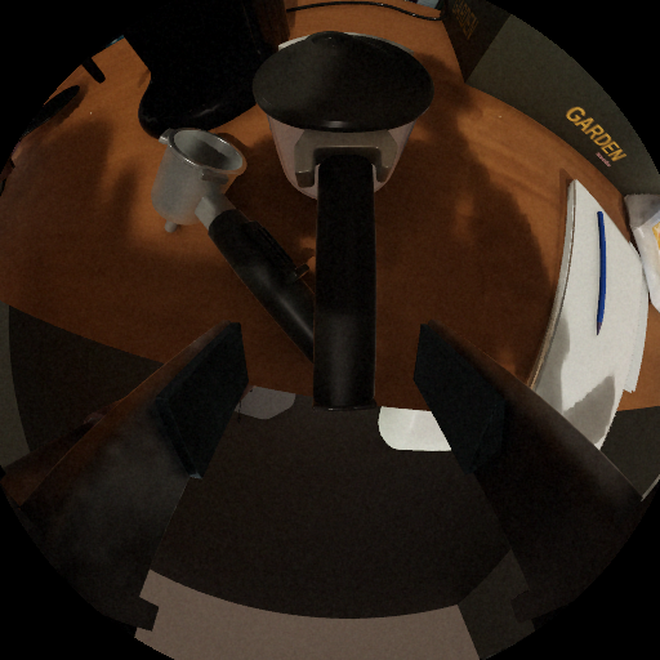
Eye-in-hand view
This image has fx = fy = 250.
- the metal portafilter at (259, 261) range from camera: 13 centimeters
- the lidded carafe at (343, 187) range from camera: 9 centimeters
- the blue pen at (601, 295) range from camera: 15 centimeters
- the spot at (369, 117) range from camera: 7 centimeters
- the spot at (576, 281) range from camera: 16 centimeters
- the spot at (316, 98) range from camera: 7 centimeters
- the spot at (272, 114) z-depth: 8 centimeters
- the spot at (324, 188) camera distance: 9 centimeters
